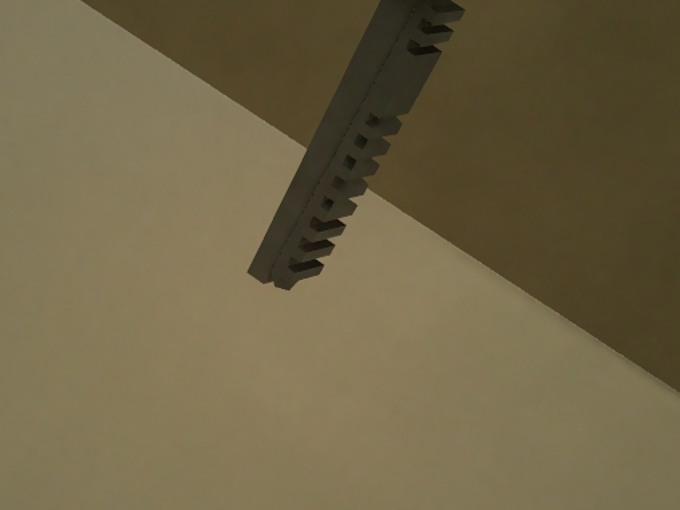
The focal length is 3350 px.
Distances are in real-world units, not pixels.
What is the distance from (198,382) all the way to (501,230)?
32.78 inches

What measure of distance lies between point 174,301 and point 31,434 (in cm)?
4.7

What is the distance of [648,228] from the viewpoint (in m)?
1.619

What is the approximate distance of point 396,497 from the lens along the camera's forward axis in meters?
0.784

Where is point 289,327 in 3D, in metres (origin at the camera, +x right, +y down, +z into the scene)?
(-0.012, 0.017, 0.803)

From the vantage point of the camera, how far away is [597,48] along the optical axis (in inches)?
65.36

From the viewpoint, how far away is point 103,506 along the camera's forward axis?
78.7 cm

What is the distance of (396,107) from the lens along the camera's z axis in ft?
1.798

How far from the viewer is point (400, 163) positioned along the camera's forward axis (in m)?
1.640

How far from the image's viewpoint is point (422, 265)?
0.808 m

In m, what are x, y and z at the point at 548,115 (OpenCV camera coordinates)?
(0.102, -0.068, 1.647)

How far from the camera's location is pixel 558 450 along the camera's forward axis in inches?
30.96

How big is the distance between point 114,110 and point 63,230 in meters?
0.034

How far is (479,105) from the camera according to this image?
1651mm

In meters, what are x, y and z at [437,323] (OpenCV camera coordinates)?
(0.023, 0.016, 0.801)

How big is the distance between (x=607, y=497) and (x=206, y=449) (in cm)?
9.5

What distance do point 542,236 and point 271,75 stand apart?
160mm
